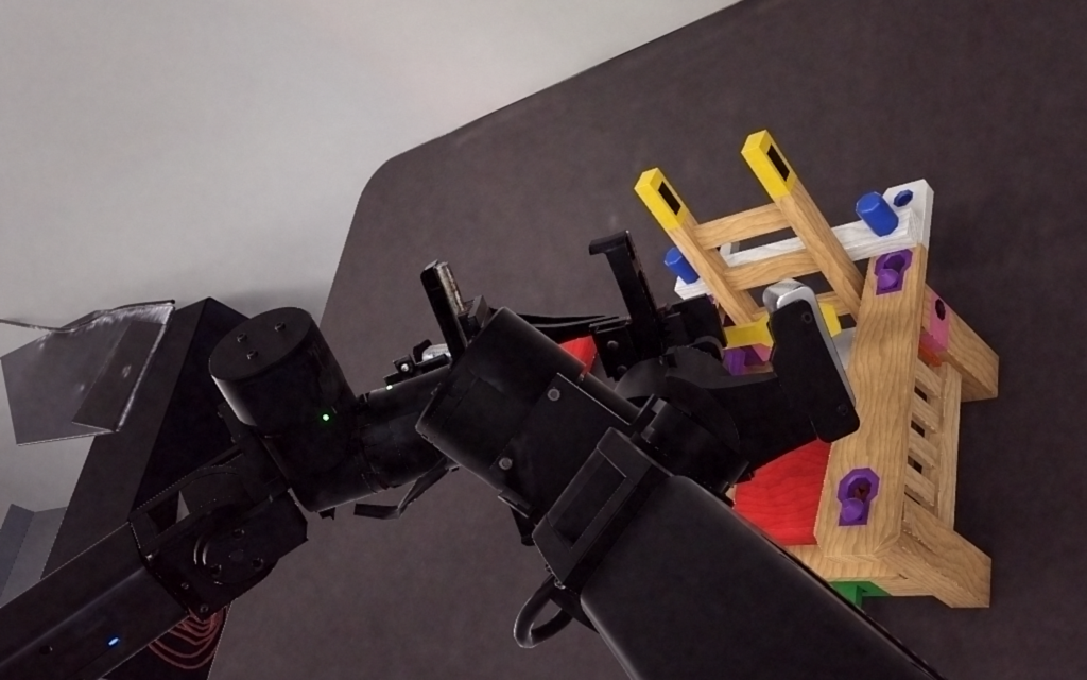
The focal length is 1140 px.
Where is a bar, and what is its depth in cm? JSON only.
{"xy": [853, 241], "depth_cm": 69.5}
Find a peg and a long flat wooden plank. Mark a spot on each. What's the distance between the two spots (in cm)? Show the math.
Peg: pixel (869, 205), depth ≈ 66.7 cm
Long flat wooden plank: pixel (891, 344), depth ≈ 64.9 cm
Gap across the image ≈ 8.2 cm
Depth gap = 66.7 - 64.9 = 1.8 cm
Straight-line distance = √(gap across the image² + depth gap²) = √(8.2² + 1.8²) = 8.4 cm
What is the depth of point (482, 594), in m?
0.98
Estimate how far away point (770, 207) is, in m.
0.68
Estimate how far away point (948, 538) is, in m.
0.65
